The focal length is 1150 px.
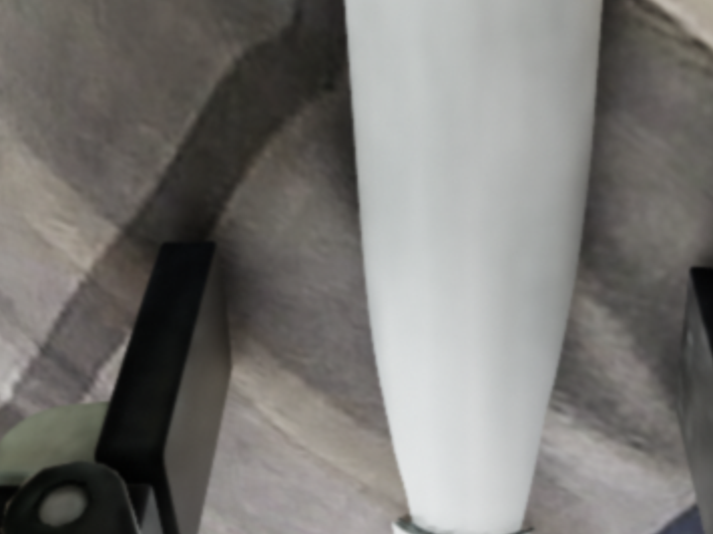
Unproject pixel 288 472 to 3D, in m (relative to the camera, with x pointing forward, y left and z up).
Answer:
(0.170, 0.009, -0.029)

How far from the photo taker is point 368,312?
154mm

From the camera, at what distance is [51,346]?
0.170m

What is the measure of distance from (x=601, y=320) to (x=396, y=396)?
0.096 feet

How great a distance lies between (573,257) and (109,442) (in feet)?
0.190

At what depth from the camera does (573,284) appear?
0.144m

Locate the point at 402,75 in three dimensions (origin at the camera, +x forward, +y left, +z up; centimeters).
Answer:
(12.0, -0.5, 2.0)

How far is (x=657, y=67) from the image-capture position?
0.422 feet

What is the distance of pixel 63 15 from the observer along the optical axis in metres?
0.146

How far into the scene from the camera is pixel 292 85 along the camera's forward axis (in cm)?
14.4

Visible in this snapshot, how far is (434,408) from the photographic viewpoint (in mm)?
151

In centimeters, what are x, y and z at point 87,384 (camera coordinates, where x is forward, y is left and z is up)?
(17.2, 3.8, -1.7)

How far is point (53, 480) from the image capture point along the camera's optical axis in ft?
0.384

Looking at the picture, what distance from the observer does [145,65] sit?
0.477 ft

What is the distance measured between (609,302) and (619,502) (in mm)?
32

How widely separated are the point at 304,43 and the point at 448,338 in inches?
1.60
